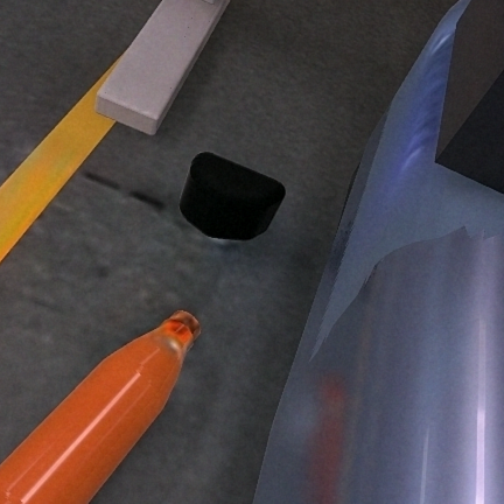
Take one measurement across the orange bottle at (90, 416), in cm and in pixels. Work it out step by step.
Actual span ≈ 5.9 cm
Edges: (68, 395), (128, 453)
Span in the image = sqrt((128 - 68)^2 + (453 - 395)^2) = 83 px
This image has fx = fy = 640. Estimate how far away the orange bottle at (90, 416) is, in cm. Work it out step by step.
Depth = focal length * actual span / span in the image = 640 * 5.9 / 83 = 45.5 cm
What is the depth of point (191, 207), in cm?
61.9
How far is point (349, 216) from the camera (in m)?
0.474
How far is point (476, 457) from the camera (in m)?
0.218
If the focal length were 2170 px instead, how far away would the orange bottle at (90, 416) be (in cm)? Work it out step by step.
Depth = focal length * actual span / span in the image = 2170 * 5.9 / 83 = 154.3 cm
